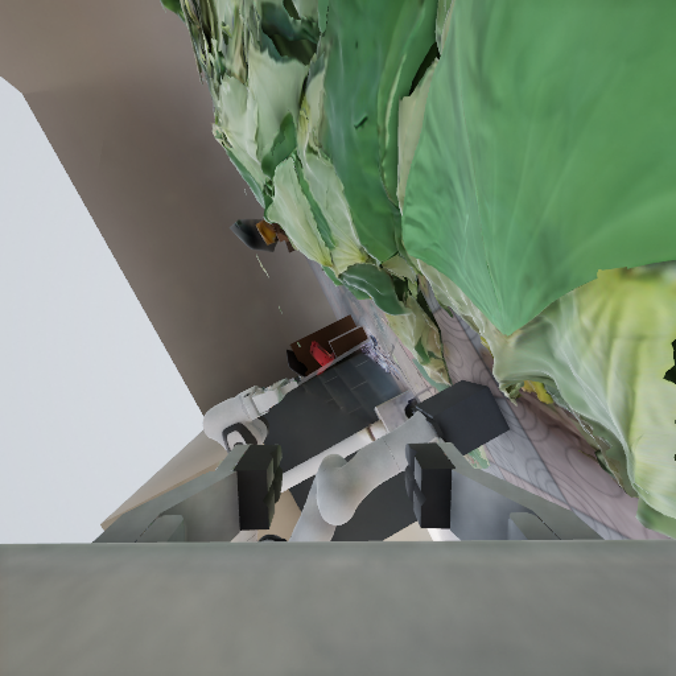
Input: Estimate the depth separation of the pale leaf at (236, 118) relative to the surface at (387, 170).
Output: 14 in
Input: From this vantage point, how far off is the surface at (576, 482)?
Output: 23 in
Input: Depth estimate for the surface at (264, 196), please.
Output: 35 in
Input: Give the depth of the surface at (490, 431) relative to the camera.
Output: 29 in
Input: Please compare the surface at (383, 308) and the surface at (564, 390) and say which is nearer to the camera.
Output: the surface at (564, 390)
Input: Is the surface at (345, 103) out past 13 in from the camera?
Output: yes
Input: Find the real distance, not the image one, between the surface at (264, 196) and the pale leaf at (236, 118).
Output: 9 in
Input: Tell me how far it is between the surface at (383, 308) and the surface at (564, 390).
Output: 24 in
